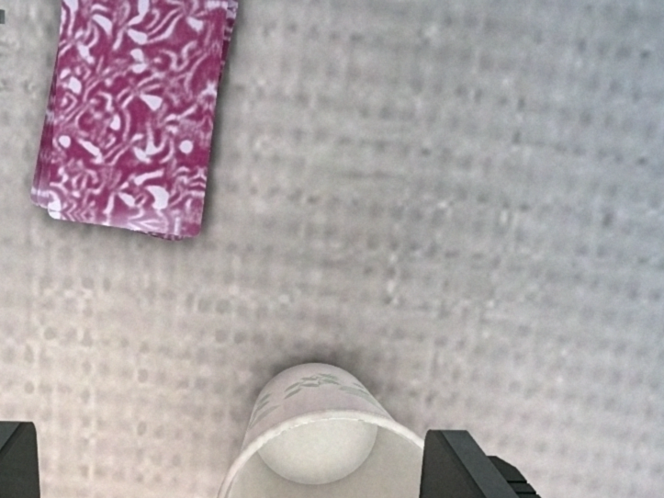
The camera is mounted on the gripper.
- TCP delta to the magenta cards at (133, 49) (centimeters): left 4; up 9; forward 15
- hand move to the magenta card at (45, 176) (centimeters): left 7; up 5; forward 15
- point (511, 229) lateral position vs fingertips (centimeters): right 10
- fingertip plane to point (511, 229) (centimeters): 15
